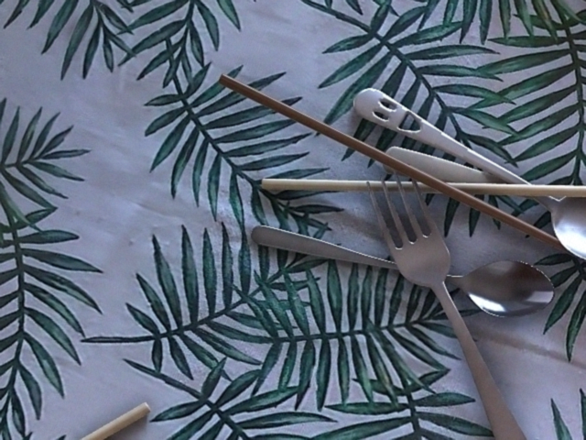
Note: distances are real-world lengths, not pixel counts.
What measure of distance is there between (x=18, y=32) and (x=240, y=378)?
8.61 inches

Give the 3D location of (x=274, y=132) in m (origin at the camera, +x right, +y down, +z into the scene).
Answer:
(-0.010, -0.045, 1.127)

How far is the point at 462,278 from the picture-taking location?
3.619 ft

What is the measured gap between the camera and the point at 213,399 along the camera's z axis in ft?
3.570

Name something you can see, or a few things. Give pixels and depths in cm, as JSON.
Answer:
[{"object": "light wooden chopstick", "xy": [126, 418], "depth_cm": 107.9}, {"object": "steel spoon", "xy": [440, 142], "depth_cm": 111.9}, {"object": "brown wooden chopstick", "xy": [517, 223], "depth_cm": 109.8}, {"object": "steel fork", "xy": [435, 266], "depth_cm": 110.2}]

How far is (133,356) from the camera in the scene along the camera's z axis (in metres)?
1.094

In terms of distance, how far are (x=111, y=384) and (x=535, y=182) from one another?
0.792 feet

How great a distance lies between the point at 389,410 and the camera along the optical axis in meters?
1.088

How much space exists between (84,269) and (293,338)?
0.368 feet

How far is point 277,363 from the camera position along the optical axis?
1094 mm

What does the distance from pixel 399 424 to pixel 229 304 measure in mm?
105

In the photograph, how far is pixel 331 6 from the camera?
1146 mm

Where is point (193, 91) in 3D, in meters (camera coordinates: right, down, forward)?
(-0.052, -0.067, 1.132)

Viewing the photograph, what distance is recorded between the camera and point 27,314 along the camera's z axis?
109.8 cm

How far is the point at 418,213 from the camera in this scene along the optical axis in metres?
1.117
